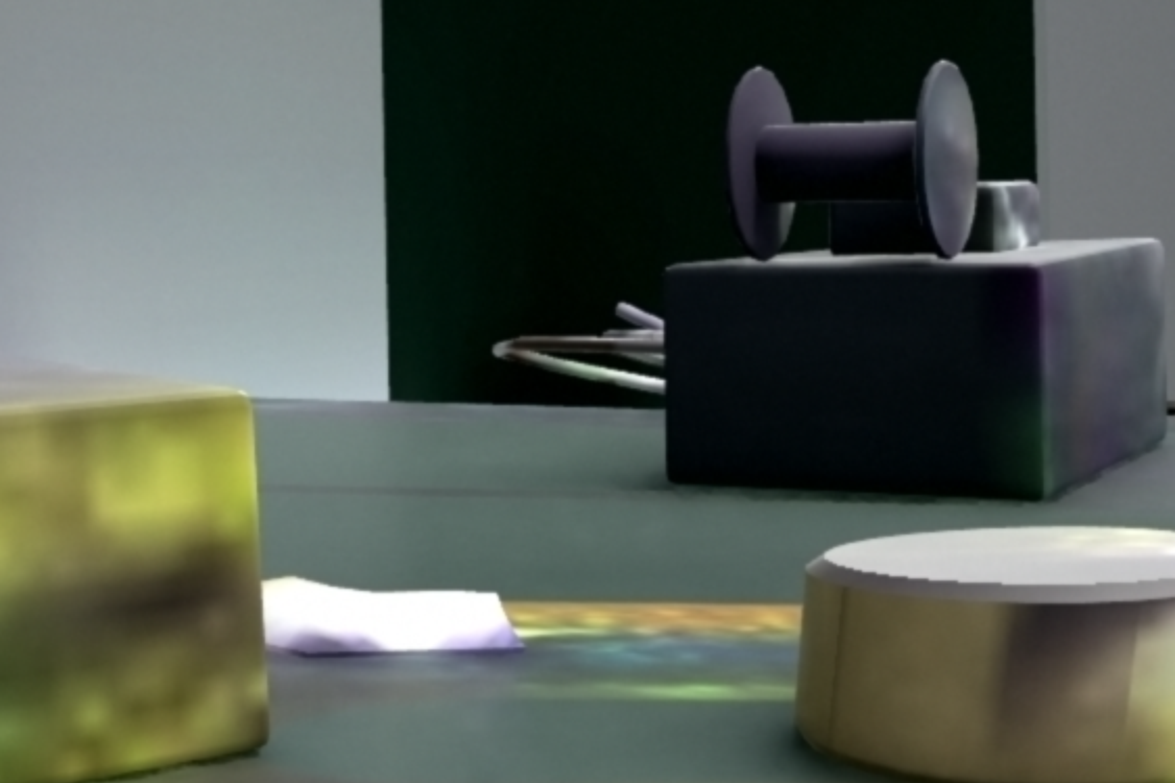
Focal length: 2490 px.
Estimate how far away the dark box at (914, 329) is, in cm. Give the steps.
Real size ≈ 11.0 cm
Endpoints: (914, 121), (914, 496)
Size in pixels = 496 - 121 = 375 px
Depth = focal length × real size / size in pixels = 2490 × 11.0 / 375 = 73.0 cm
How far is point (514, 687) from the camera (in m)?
0.463
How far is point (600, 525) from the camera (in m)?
0.681
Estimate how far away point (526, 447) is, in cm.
88.3
